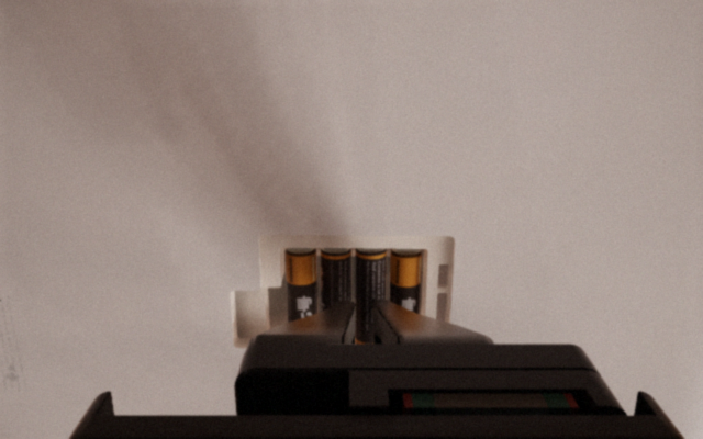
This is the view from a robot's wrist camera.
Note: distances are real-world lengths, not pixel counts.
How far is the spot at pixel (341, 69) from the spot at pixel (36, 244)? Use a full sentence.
Between the spot at pixel (341, 69) and the spot at pixel (36, 244), the distance is 109mm.
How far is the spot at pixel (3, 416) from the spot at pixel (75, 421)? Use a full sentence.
Between the spot at pixel (3, 416) and the spot at pixel (75, 421), the distance is 25mm.
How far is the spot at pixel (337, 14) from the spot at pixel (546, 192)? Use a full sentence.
Between the spot at pixel (337, 14) and the spot at pixel (546, 192), the distance is 80mm.
